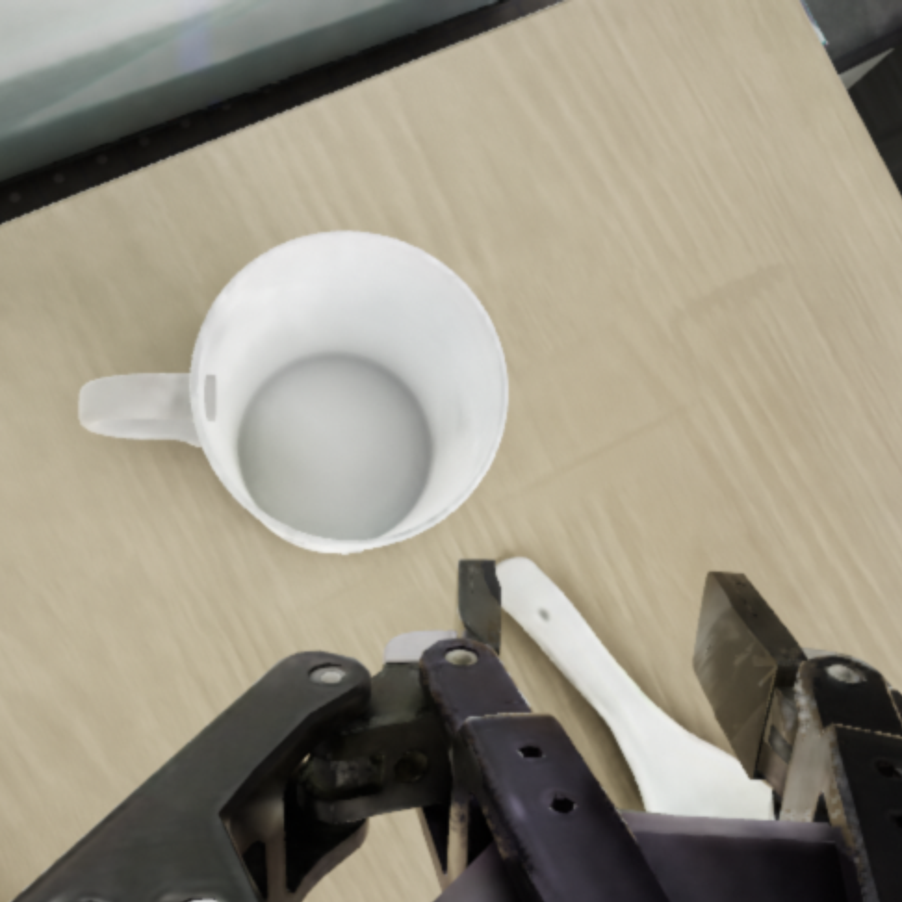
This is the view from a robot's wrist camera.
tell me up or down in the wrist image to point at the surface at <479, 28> Up.
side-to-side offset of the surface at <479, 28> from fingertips 1.6 centimeters to the left.
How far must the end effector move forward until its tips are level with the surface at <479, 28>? Approximately 33.8 centimeters.
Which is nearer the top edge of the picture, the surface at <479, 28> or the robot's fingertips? The surface at <479, 28>.
